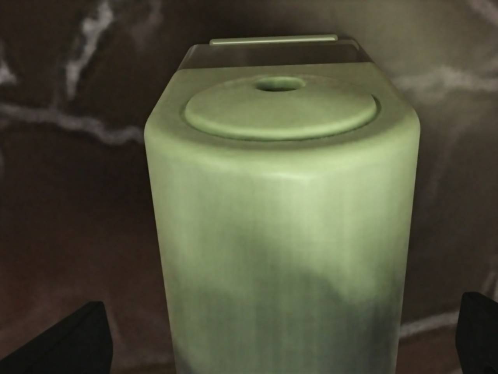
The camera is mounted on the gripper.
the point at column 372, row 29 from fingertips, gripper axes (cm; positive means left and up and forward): (-2.5, 4.8, 6.1)
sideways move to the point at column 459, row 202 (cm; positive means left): -5.8
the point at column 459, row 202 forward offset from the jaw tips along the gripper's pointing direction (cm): 6.0
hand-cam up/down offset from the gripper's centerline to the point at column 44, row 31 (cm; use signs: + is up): 4.7
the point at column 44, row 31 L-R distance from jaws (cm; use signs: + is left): 6.5
